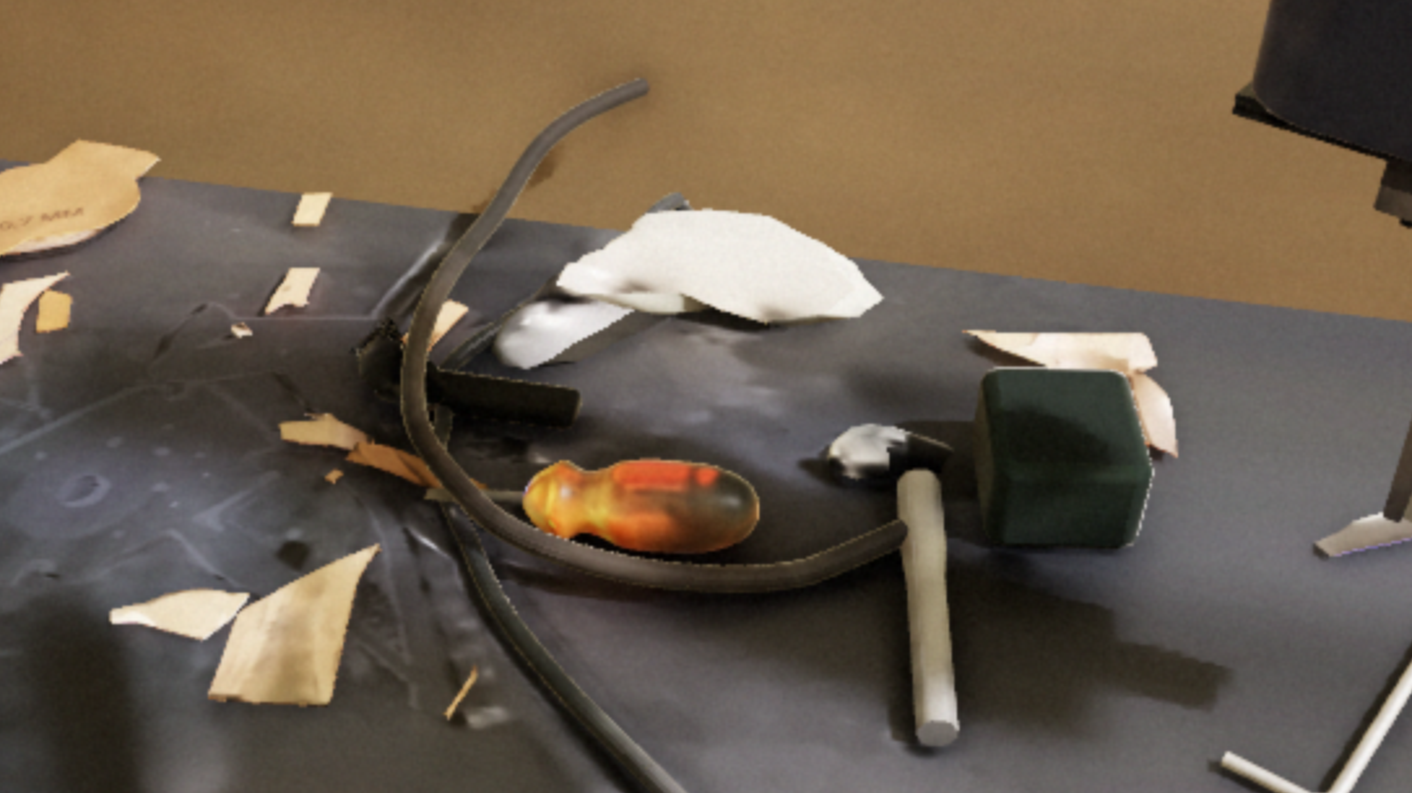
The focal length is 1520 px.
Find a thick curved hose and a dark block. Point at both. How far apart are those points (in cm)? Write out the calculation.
Thick curved hose: at (492, 214), depth ≈ 58.5 cm
Dark block: at (1072, 490), depth ≈ 45.9 cm
Difference in the image plane ≈ 21.5 cm
Depth difference = 58.5 - 45.9 = 12.6 cm
Total distance = √(difference in the image plane² + depth difference²) = √(21.5² + 12.6²) = 24.9 cm
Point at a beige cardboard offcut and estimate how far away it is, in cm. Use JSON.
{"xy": [261, 659], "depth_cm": 45.1}
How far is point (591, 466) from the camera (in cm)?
51.6
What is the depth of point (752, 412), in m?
0.535
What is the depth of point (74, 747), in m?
0.430
